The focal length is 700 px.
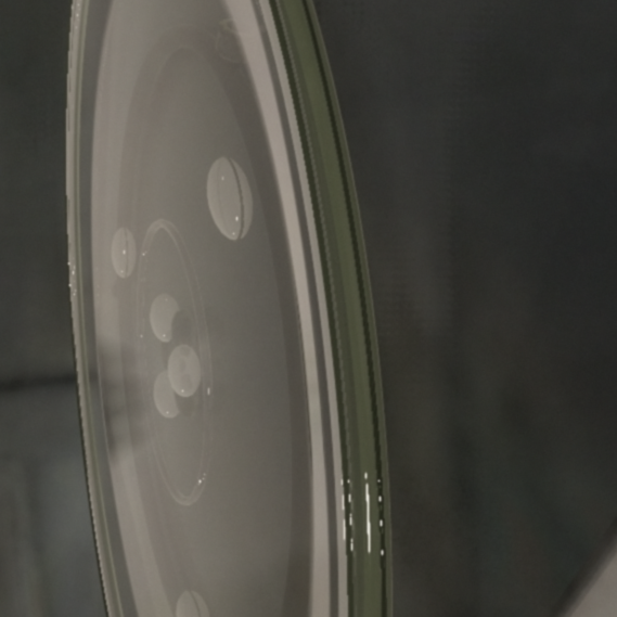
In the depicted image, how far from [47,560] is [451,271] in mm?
272

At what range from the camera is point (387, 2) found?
0.09 metres

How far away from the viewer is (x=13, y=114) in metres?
0.29

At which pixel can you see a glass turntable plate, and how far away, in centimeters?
[174, 34], 15.4 centimeters

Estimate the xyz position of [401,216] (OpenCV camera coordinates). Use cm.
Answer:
(1.3, -1.3, 9.7)

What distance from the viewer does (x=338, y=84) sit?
0.364ft

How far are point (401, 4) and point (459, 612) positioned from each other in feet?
0.26

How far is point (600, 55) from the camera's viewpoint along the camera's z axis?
0.200ft

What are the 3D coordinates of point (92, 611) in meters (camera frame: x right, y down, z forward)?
(-0.083, 0.118, 0.290)

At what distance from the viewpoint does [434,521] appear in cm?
9.5

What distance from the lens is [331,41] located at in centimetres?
11.2

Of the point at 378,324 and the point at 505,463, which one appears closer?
the point at 505,463

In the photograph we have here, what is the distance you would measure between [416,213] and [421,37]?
0.073 feet

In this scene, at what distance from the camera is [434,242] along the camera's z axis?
0.09 metres

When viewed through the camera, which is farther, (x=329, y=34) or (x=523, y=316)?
(x=329, y=34)

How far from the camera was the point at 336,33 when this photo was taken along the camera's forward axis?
0.11 m

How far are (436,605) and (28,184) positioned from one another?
0.27 m
